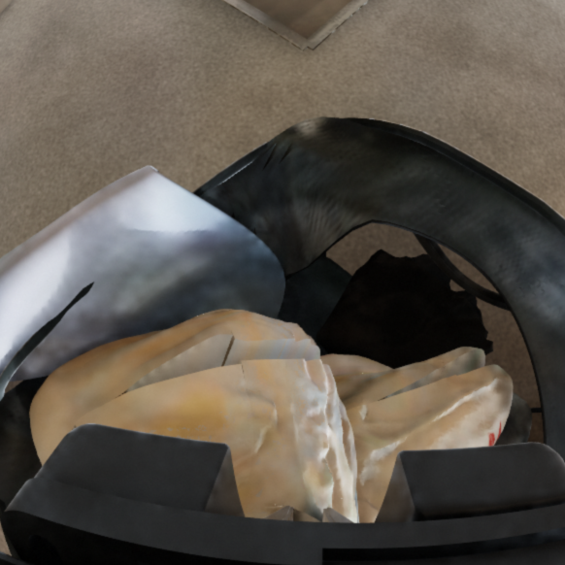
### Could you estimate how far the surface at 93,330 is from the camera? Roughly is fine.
about 24 centimetres

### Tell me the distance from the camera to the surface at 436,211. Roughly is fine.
about 22 centimetres

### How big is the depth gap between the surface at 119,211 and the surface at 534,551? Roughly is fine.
about 18 centimetres

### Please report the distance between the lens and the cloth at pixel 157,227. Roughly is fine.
about 22 centimetres

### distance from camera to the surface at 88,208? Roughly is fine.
about 21 centimetres

